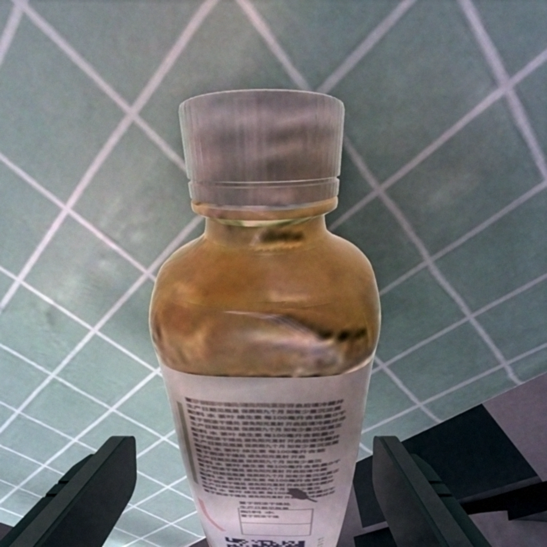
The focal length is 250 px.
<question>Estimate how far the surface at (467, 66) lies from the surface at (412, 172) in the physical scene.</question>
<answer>Somewhere around 3.2 cm.</answer>
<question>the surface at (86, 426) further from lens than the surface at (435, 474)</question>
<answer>yes</answer>
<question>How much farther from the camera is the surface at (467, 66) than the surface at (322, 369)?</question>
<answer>2.1 cm more distance.</answer>
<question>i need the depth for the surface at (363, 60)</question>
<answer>It's about 8.0 cm away.</answer>
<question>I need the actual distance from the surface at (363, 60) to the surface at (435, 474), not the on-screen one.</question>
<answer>Somewhere around 12.9 cm.</answer>
